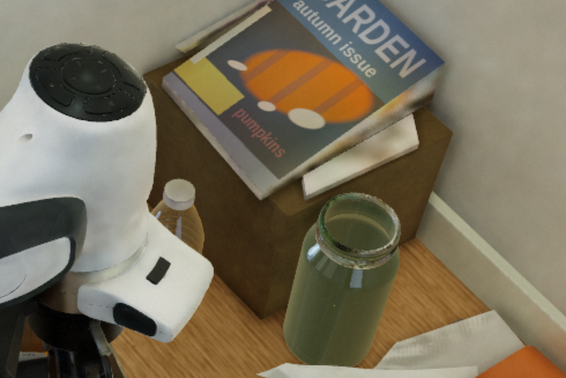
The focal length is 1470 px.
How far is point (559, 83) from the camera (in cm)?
131.5
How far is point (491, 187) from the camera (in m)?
1.45
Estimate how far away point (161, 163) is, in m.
1.50
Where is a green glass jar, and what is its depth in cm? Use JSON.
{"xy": [362, 252], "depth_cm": 131.4}
